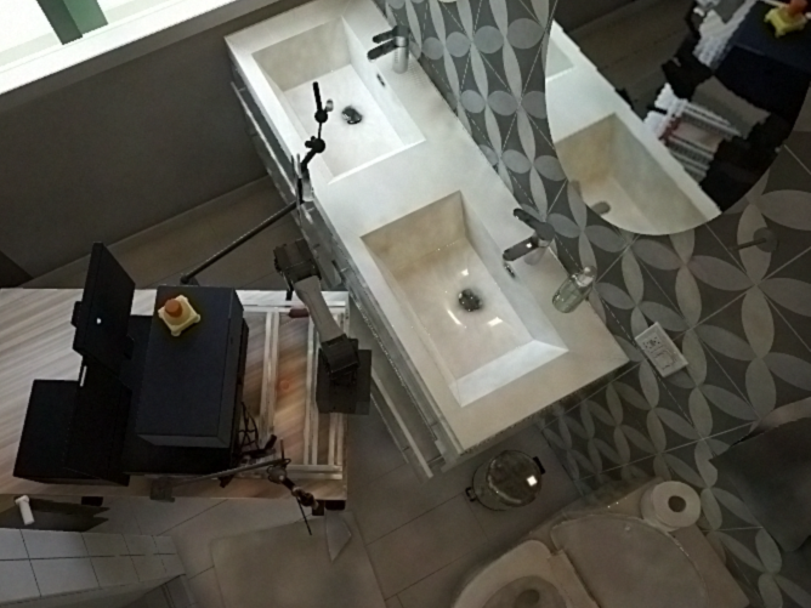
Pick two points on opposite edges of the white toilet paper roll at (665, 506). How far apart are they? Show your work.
True size ≈ 14.6 cm
Opposite edges: (642, 513), (699, 497)
Size in the image = √((699 - 642)² + (513 - 497)²) = 59 px
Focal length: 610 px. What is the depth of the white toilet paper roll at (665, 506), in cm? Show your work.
Depth = focal length · true size / size in the image = 610 · 14.6 / 59 = 150.9 cm
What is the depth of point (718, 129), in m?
0.993
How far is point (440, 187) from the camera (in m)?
1.758
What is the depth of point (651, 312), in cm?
139.7
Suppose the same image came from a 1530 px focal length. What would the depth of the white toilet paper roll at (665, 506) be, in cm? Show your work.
Depth = focal length · true size / size in the image = 1530 · 14.6 / 59 = 378.6 cm
